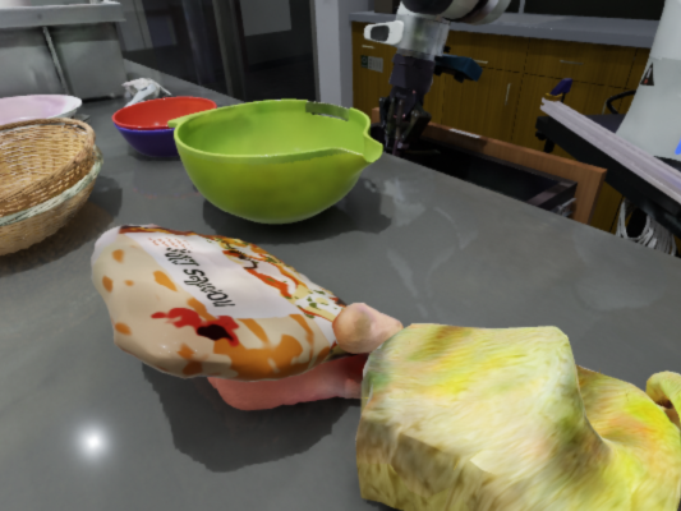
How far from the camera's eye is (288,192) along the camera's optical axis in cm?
37.3

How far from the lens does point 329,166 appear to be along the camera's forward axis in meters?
0.373

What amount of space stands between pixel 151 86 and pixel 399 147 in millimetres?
458

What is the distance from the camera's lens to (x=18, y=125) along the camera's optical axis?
0.517 m

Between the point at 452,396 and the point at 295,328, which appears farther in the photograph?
the point at 295,328

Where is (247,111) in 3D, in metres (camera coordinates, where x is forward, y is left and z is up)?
(0.504, 0.106, 0.165)

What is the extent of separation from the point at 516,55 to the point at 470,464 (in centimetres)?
221.9

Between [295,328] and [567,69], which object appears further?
[567,69]

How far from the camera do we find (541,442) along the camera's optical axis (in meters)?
0.151

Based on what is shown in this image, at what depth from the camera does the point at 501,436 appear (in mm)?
154

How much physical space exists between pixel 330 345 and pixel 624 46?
78.42 inches

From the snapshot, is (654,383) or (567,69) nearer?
(654,383)

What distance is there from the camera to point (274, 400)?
9.62 inches

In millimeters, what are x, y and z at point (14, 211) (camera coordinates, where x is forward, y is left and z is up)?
(369, 268, 36)

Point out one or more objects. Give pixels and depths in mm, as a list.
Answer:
- green bowl [243,170]: 358 mm
- tan wicker basket [42,230]: 398 mm

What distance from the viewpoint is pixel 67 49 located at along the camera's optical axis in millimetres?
833

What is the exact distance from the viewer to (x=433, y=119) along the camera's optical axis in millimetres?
2492

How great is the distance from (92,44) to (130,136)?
41.1 centimetres
